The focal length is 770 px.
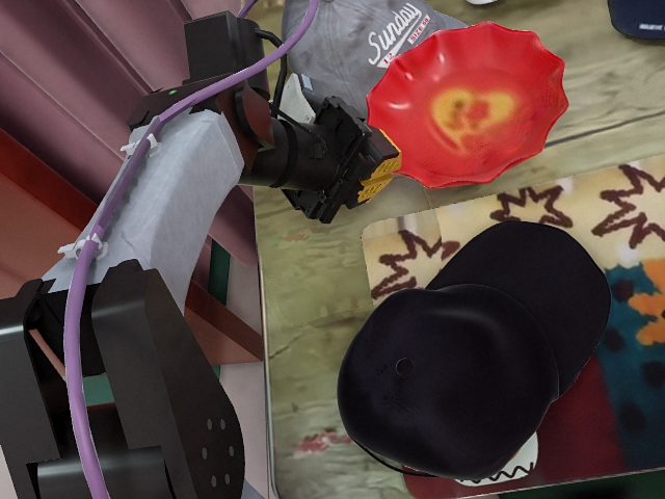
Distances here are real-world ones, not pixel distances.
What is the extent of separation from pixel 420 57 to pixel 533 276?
251 millimetres

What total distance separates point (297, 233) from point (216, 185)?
0.397 meters

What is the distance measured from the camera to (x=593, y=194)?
77.9 centimetres

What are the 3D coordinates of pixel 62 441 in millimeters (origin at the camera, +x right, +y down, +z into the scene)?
(-127, 90, 364)

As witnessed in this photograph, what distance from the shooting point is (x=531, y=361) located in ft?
2.219

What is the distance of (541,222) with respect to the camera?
784mm

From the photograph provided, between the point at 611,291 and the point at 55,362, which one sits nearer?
the point at 611,291

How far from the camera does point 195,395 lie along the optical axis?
0.358 meters

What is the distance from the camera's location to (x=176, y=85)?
1.012 metres

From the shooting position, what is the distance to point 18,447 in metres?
0.356

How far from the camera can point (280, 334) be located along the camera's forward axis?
827mm

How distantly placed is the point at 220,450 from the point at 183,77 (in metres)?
0.730

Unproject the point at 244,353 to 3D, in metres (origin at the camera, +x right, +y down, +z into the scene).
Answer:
(-0.150, 0.179, 1.323)

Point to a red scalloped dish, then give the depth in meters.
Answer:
(499, 83), 0.768 meters

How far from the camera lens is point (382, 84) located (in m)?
0.785

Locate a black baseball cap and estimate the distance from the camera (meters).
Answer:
(527,340), 0.690 meters

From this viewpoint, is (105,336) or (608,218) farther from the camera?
(608,218)

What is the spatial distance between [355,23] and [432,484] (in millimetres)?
484
